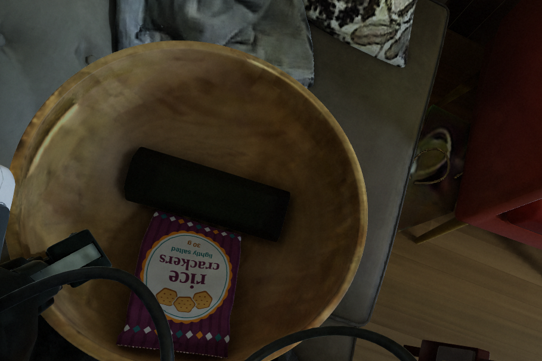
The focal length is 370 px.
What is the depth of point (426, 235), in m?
1.24
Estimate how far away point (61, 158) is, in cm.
31.5
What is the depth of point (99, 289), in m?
0.33
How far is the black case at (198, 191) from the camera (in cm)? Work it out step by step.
True size ≈ 16.0 cm
Endpoints: (127, 171), (284, 216)
Apparent size = √((284 - 127)² + (216 - 171)²) = 163 px
Depth = focal length · true size / apparent size = 370 · 16.0 / 163 = 36.3 cm
